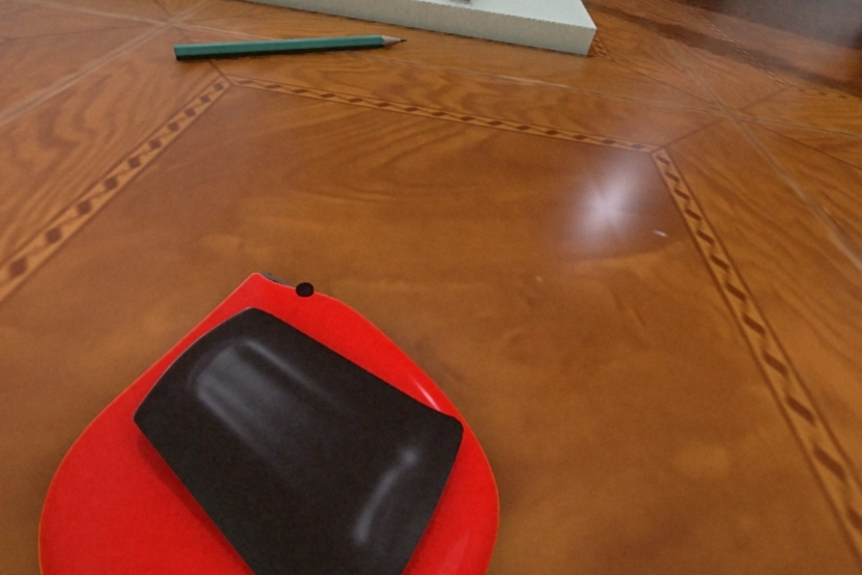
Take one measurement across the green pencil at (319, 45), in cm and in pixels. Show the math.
Real size ≈ 15.4 cm
Endpoints: (175, 53), (402, 41)
Apparent size = sqrt((402 - 175)^2 + (53 - 41)^2) = 227 px
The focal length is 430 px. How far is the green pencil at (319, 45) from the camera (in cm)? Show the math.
Depth = focal length * real size / apparent size = 430 * 15.4 / 227 = 29.2 cm
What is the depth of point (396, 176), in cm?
20.1
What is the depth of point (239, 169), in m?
0.19
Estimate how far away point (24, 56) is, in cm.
24.7
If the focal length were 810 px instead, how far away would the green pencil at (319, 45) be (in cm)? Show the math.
Depth = focal length * real size / apparent size = 810 * 15.4 / 227 = 55.0 cm
